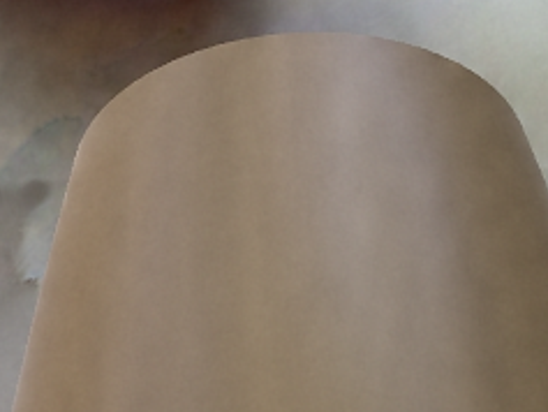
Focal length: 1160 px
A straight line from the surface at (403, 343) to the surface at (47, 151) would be 16.8 cm long.
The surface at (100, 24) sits 26.1 cm from the camera.
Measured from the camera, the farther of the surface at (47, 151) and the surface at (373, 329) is the surface at (47, 151).
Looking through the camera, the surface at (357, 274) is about 9.3 cm away.
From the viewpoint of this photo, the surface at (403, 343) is 8.9 cm away.
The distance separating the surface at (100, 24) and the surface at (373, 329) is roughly 18.5 cm.
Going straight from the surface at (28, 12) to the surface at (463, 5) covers 9.7 cm.
